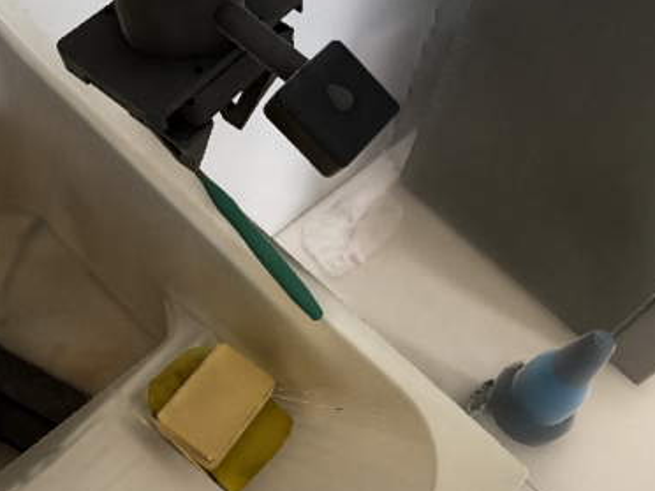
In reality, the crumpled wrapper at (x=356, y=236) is 13.8 cm wide.
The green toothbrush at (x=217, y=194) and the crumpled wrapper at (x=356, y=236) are 105.3 cm apart.
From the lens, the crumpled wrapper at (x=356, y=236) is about 148.7 cm away.
